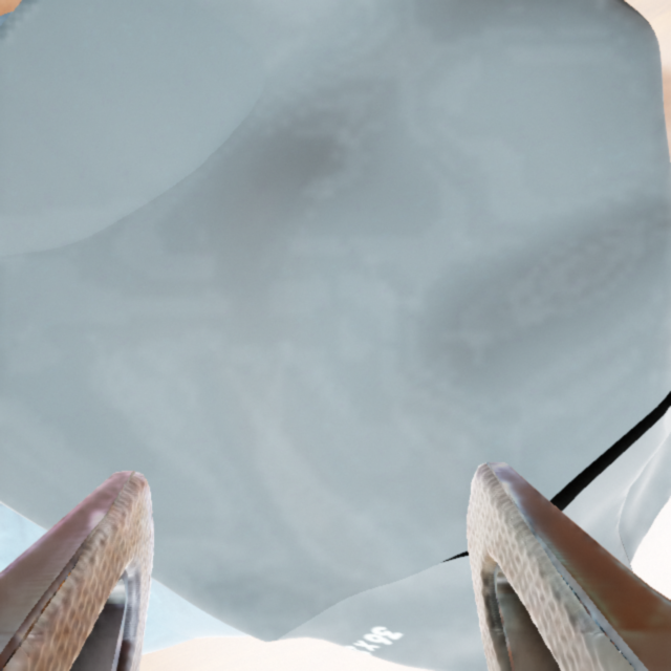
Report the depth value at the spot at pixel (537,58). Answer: It's 16.5cm away.
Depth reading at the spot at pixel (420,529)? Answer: It's about 18.8cm away.
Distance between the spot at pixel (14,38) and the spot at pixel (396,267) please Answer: About 11.3cm.
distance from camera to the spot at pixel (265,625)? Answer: It's 21.8cm away.
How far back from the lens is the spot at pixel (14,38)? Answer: The camera is 17.3cm from the spot at pixel (14,38).
